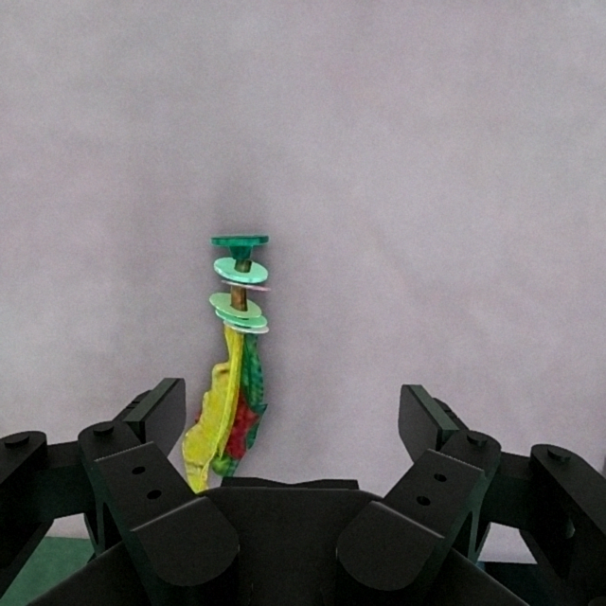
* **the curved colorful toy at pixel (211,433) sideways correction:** Left: 5.9 centimetres
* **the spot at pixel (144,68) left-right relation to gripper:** Left
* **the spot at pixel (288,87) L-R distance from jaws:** Left: 0.4 centimetres
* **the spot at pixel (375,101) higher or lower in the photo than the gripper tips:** Higher
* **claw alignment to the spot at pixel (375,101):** Right: 5.4 centimetres; up: 15.6 centimetres
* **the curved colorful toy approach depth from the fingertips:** 9.4 centimetres
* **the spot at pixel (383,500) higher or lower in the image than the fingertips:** Lower
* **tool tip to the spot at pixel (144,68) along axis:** 11.9 centimetres
